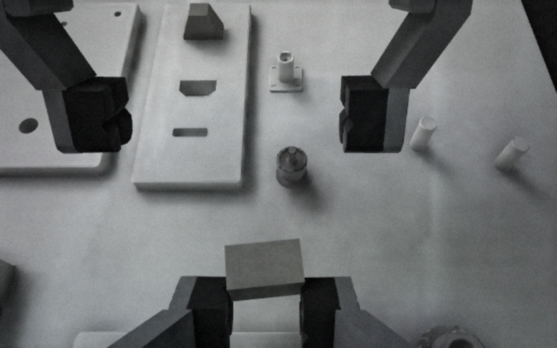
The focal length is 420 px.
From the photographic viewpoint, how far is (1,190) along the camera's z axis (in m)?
0.20

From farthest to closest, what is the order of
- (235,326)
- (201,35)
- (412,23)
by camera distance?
1. (201,35)
2. (235,326)
3. (412,23)

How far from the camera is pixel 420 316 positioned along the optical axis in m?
0.17

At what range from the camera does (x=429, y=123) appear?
189mm

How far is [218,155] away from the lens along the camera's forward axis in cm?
19.6

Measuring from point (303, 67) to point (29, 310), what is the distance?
0.563 feet

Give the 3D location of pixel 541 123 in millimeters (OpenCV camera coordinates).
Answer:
(131, -25, 210)

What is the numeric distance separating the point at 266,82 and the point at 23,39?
14.0 centimetres

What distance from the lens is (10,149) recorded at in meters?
0.20

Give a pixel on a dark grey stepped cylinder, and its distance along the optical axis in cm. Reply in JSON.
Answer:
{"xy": [285, 174], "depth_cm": 18.6}

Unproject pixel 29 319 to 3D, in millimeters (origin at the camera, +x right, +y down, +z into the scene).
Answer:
(-100, 59, 171)

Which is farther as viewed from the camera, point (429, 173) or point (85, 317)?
point (429, 173)

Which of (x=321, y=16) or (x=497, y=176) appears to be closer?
(x=497, y=176)

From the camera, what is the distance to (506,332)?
0.17 metres

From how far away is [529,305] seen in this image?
16.9cm

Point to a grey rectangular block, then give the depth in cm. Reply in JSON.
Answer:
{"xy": [256, 272], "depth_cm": 11.4}

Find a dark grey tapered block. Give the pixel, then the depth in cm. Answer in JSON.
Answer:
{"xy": [201, 26], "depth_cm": 22.2}

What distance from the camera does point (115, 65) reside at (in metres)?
0.22

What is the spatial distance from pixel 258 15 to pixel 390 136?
17.2cm

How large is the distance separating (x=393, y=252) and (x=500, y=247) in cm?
4.6
